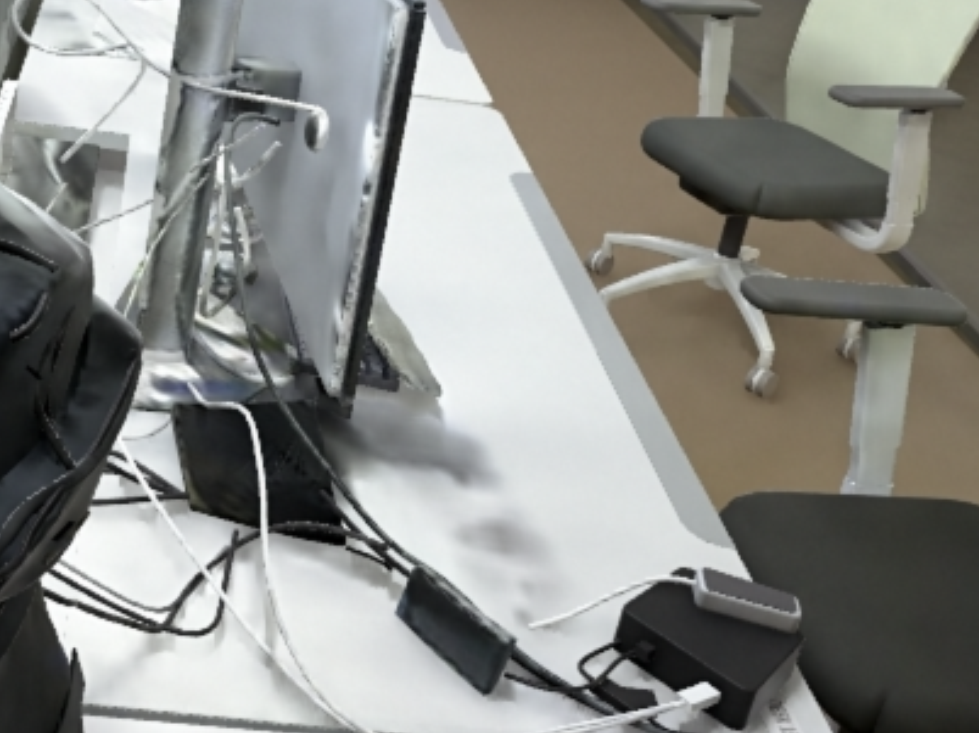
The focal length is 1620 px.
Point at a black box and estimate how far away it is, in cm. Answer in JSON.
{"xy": [673, 629], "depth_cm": 127.6}
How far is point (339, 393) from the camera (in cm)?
143.7
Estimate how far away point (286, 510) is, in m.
1.414
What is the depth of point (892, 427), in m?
2.284
